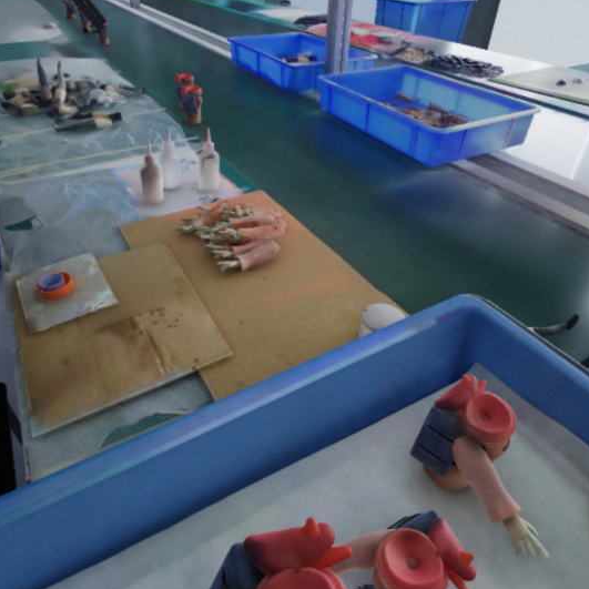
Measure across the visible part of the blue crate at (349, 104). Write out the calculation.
Real size ≈ 45.5 cm
Edges: (320, 84), (515, 146)
Apparent size = √((515 − 320)² + (146 − 84)²) = 205 px
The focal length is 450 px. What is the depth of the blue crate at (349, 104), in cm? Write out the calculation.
Distance from the camera = focal length × real size ÷ apparent size = 450 × 45.5 ÷ 205 = 99.9 cm
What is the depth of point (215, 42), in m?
1.820
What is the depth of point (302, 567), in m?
0.154
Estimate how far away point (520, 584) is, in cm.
28.3
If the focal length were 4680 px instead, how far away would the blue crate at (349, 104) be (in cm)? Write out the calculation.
Distance from the camera = focal length × real size ÷ apparent size = 4680 × 45.5 ÷ 205 = 1038.7 cm
